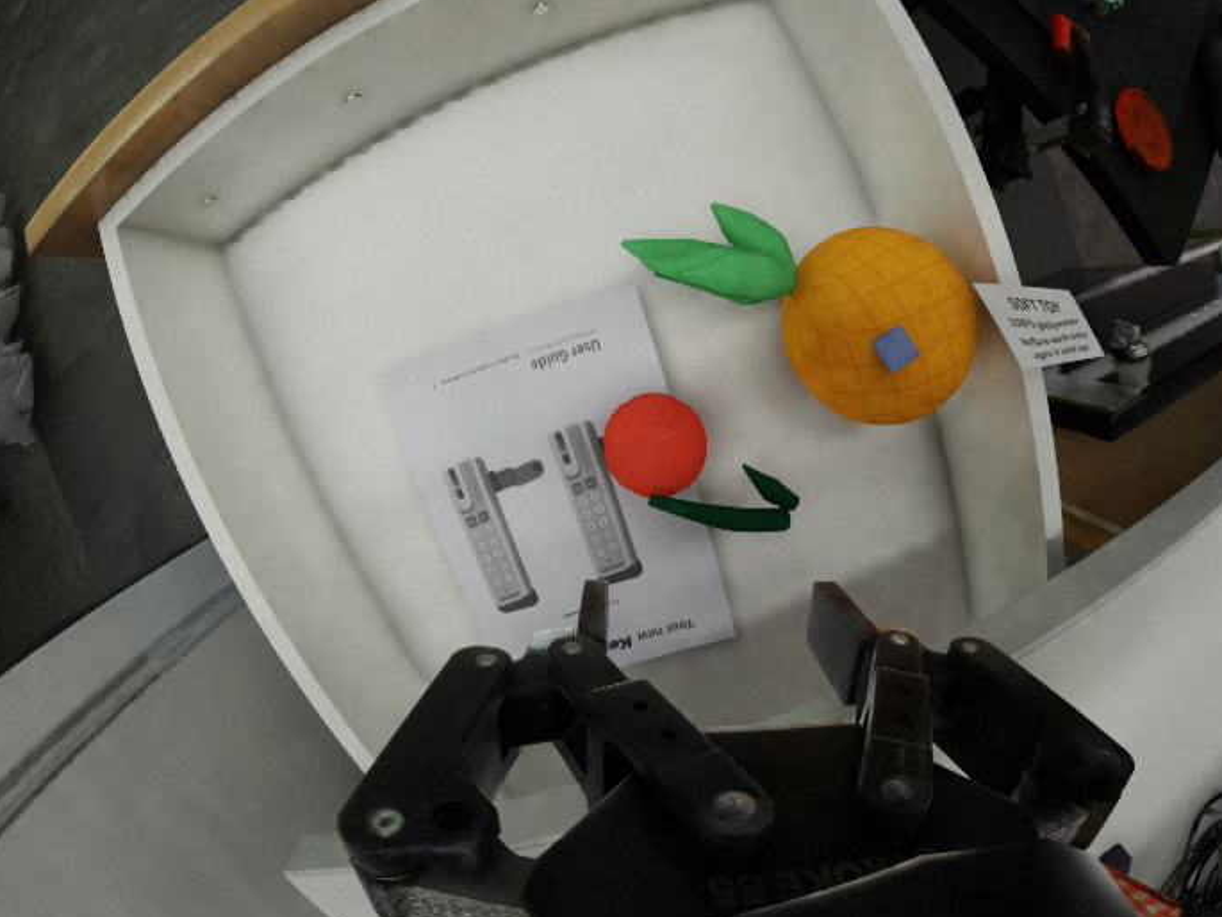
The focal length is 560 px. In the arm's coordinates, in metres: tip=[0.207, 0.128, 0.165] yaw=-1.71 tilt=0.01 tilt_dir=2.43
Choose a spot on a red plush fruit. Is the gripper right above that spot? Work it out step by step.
Red plush fruit: pixel (655, 452)
Spot straight below the gripper: (675, 512)
Gap right in the picture: about -0.010 m
Gap up in the picture: about 0.029 m
Picture right, in the arm's axes = (cos(yaw), sin(yaw)) = (cos(-1.71), sin(-1.71)) = (-0.139, -0.990)
Picture up, in the arm's axes = (-sin(yaw), cos(yaw)) = (0.990, -0.139)
Move = gap right * picture right + gap up * picture up = -0.010 * (-0.139, -0.990) + 0.029 * (0.990, -0.139) = (0.030, 0.006) m
New position = tip + move = (0.207, 0.128) + (0.030, 0.006) = (0.237, 0.134) m
Distance to move = sqrt(0.030^2 + 0.006^2) = 0.031 m
Lined up (within 0.02 m)? 0.031 >= 0.02, so no
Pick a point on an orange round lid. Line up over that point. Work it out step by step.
Orange round lid: pixel (1142, 148)
Spot straight below the gripper: (675, 512)
Gap right in the picture: about 0.323 m
Gap up in the picture: about 0.260 m
Picture right, in the arm's axes = (cos(yaw), sin(yaw)) = (cos(-1.71), sin(-1.71)) = (-0.139, -0.990)
Picture up, in the arm's axes = (-sin(yaw), cos(yaw)) = (0.990, -0.139)
Move = gap right * picture right + gap up * picture up = 0.323 * (-0.139, -0.990) + 0.260 * (0.990, -0.139) = (0.213, -0.356) m
New position = tip + move = (0.207, 0.128) + (0.213, -0.356) = (0.420, -0.228) m
Distance to move = sqrt(0.213^2 + (-0.356)^2) = 0.415 m
Lined up before moving (within 0.02 m)? 0.415 >= 0.02, so no
